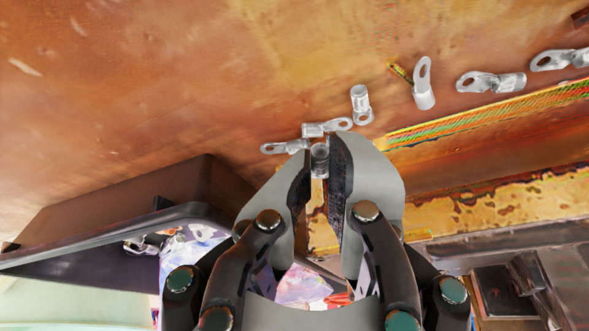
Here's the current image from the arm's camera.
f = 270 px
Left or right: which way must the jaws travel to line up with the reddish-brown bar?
right
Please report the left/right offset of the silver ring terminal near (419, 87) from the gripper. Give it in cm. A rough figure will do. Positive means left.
-5
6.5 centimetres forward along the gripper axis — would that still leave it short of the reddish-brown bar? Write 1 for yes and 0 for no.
0
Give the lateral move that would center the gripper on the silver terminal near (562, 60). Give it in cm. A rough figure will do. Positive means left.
-13
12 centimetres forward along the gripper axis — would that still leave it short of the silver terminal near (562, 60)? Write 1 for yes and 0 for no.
0
